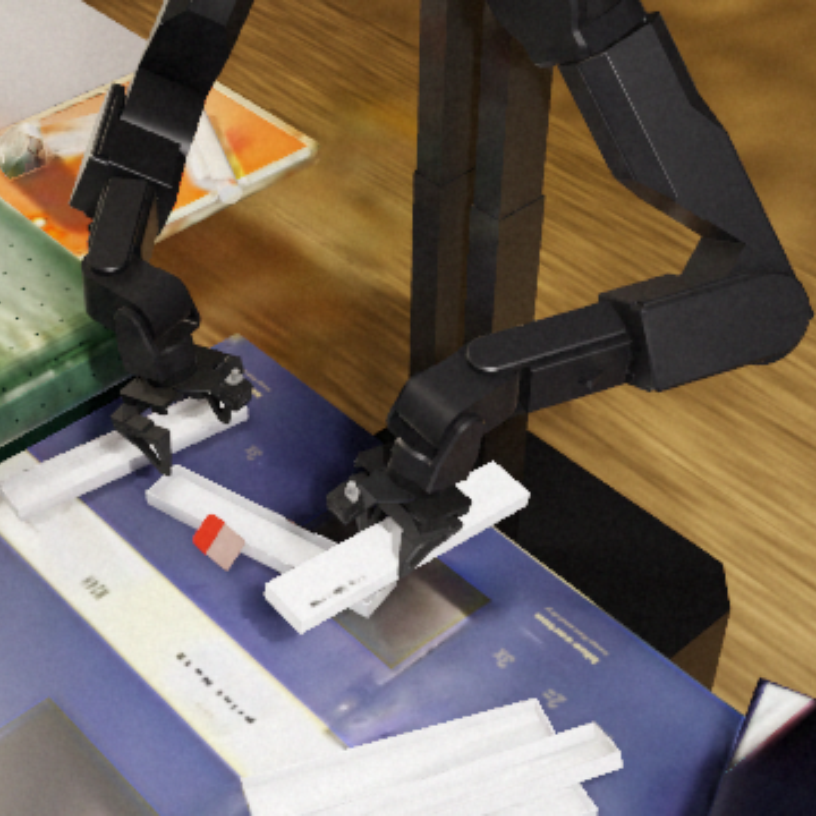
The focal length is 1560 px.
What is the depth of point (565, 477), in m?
2.40
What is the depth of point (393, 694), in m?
1.55
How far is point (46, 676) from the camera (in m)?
1.58
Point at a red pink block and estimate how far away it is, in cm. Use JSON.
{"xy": [221, 533], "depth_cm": 169.1}
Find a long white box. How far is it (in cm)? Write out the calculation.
Position in the image: (327, 576)
Edges: (327, 551), (355, 602)
Size in the image = √((355 − 327)² + (602 − 551)²) = 58 px
True size ≈ 5.8 cm
Distance = focal length × true size / size in the image = 1560 × 5.8 / 58 = 156.0 cm
